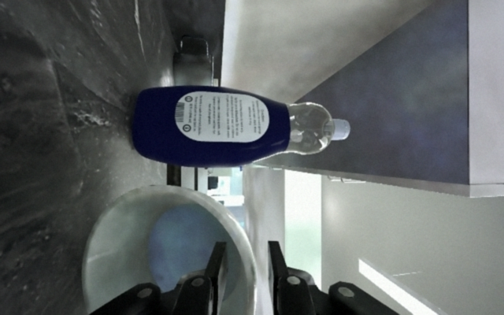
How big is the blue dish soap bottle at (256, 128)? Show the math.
Actual size ≈ 23.1 cm
Edge pixels: (132, 123), (334, 132)
Apparent size = sqrt((334 - 132)^2 + (132 - 123)^2) = 202 px
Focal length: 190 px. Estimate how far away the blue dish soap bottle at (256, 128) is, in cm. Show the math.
Distance from the camera = focal length * actual size / apparent size = 190 * 23.1 / 202 = 21.7 cm
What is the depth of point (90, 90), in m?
0.139
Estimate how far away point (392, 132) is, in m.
0.410
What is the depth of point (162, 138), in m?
0.201
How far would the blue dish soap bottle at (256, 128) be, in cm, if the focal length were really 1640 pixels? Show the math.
Distance from the camera = focal length * actual size / apparent size = 1640 * 23.1 / 202 = 187.5 cm
